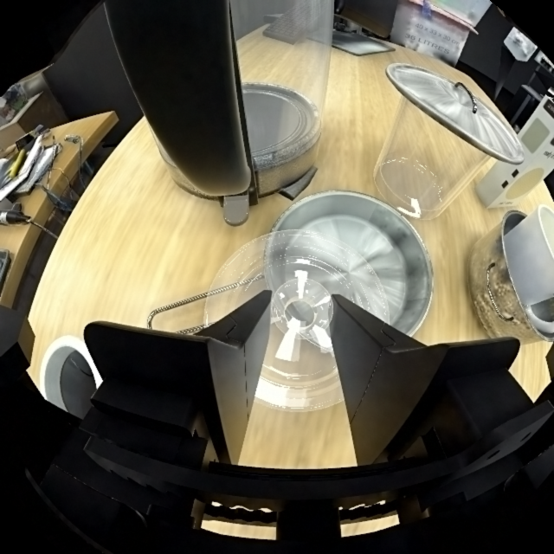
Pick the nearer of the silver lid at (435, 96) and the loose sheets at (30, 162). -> The silver lid, it seems.
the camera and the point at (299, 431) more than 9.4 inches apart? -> Nope
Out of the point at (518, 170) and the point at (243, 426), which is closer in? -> Looks like the point at (243, 426).
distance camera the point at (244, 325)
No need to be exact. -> Close to 3 inches.
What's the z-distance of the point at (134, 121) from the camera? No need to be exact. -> Close to 45 inches.
